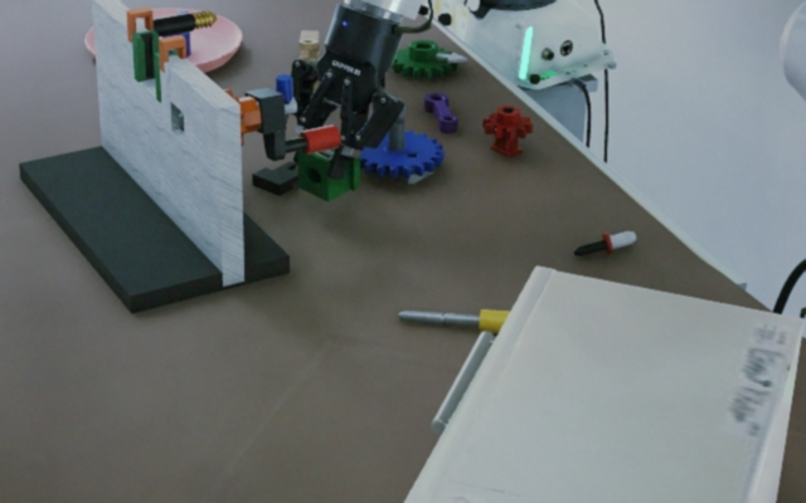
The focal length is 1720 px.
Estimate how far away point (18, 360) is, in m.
1.584
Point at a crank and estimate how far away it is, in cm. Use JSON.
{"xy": [312, 138], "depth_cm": 171.0}
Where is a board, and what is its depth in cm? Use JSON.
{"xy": [130, 191], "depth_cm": 183.6}
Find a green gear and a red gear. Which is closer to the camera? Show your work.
Green gear: at (420, 52), depth ≈ 216.9 cm
Red gear: at (499, 123), depth ≈ 196.2 cm
Comparison: 196.2 < 216.9
Closer: red gear
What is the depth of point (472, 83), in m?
2.157
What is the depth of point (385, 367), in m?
1.586
